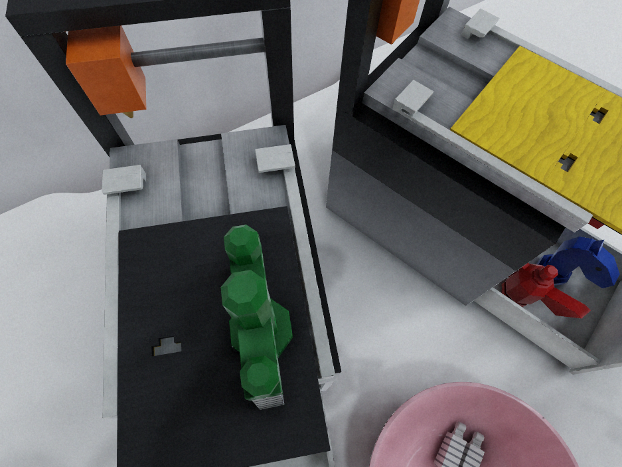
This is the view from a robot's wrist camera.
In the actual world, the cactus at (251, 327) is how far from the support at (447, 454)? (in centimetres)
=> about 24.3 centimetres
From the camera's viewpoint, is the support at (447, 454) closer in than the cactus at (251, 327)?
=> no
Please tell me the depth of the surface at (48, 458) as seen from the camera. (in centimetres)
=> about 31.9 centimetres
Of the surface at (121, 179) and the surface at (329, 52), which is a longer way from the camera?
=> the surface at (329, 52)
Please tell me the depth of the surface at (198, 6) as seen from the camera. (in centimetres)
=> about 18.6 centimetres
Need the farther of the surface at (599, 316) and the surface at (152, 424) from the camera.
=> the surface at (599, 316)
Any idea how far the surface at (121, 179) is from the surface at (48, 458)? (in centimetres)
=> about 26.3 centimetres
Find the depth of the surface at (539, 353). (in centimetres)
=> about 36.6 centimetres
